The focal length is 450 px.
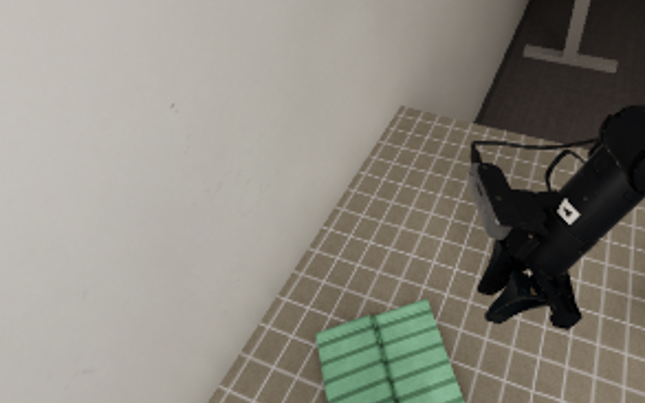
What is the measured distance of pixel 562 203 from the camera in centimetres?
36.7

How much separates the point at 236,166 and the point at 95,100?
201 mm

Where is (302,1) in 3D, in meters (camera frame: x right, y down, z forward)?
(-0.016, -0.274, 0.604)

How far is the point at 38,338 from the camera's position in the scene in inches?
18.17

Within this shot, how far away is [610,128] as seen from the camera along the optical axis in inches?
13.19

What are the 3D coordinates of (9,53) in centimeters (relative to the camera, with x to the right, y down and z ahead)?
(-20.1, -10.6, 36.2)

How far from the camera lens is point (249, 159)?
2.034 feet

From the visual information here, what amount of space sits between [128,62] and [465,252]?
0.563m

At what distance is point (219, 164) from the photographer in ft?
1.883

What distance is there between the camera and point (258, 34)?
1.823 ft

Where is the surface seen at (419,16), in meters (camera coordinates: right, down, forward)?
(0.234, -0.431, 0.975)

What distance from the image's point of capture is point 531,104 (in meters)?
1.996

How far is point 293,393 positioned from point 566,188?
0.483m

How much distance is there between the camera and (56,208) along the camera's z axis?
0.431m

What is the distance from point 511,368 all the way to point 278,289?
0.381 meters

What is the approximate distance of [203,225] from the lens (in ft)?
1.927

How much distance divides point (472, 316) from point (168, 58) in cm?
53.7
